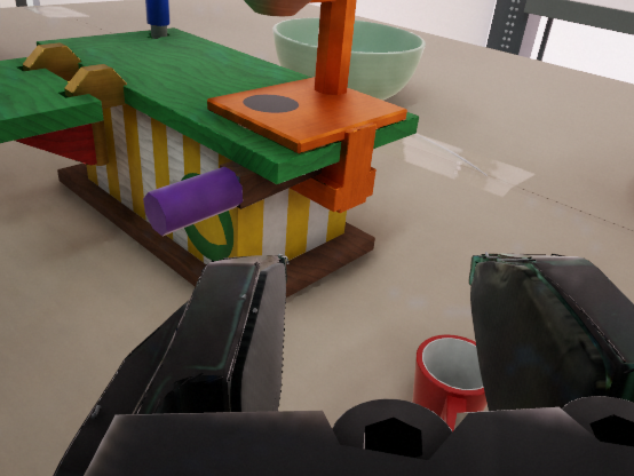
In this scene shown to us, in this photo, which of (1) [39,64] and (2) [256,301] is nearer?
(2) [256,301]

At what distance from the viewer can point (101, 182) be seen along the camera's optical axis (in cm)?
30.1

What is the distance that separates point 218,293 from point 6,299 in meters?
0.207

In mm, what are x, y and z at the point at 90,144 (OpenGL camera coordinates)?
(-110, 45, -272)

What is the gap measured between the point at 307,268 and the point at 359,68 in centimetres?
23.0

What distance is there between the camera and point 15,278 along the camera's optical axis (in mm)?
249

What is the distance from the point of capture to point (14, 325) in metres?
0.224

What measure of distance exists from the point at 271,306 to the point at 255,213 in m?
0.151

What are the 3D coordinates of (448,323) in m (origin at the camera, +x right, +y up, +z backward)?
(0.058, -0.038, -0.246)

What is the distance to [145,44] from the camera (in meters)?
0.298

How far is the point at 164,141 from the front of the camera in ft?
0.790

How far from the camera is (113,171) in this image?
286 mm

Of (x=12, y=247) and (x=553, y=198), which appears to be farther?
(x=553, y=198)

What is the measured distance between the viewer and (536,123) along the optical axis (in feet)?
1.613

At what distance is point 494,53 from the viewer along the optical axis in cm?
72.0

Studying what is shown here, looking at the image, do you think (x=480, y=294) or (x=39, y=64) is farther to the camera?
(x=39, y=64)

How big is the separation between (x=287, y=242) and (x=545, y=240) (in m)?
0.156

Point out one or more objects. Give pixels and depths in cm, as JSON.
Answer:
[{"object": "purple brown bar", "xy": [227, 190], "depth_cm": 18.8}, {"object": "juicer", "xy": [339, 189], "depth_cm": 21.1}]
